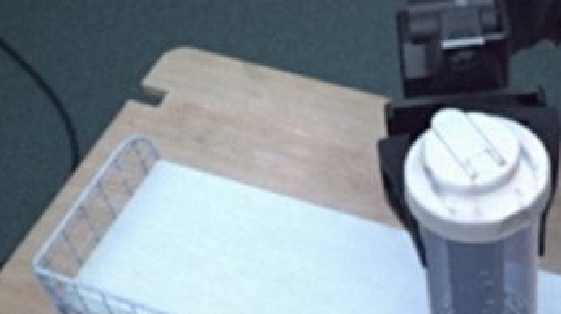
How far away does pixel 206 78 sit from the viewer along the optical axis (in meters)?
1.30

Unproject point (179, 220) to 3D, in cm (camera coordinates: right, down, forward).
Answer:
(-8.0, 5.1, 90.3)

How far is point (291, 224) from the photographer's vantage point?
2.889 ft

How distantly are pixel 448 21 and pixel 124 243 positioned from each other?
0.37 m

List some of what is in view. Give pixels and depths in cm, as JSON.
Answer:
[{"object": "lidded bottle", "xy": [482, 288], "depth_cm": 65.9}]

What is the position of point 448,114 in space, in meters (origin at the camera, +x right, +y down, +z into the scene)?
(0.097, -0.025, 0.648)

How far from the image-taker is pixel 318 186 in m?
1.17

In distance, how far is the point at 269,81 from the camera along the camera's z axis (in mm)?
1282

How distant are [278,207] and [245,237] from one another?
0.04 meters

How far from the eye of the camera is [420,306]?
0.81 meters

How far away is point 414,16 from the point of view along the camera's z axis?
0.75 m

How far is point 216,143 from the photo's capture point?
48.61 inches

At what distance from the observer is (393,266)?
0.84 meters
